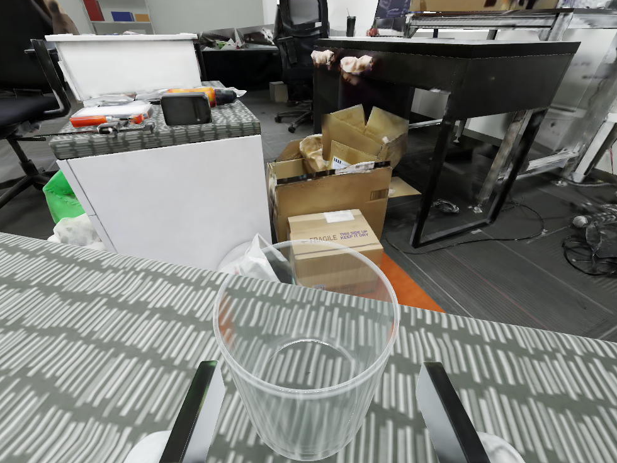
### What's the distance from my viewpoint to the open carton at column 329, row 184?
roughly 981 mm

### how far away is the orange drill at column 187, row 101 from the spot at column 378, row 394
roughly 736 mm

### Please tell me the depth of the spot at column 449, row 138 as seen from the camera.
roughly 903 mm

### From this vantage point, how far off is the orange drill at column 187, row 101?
roughly 666 mm

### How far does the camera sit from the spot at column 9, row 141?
roughly 1329 mm

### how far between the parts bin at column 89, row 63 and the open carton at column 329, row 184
roughly 851 mm

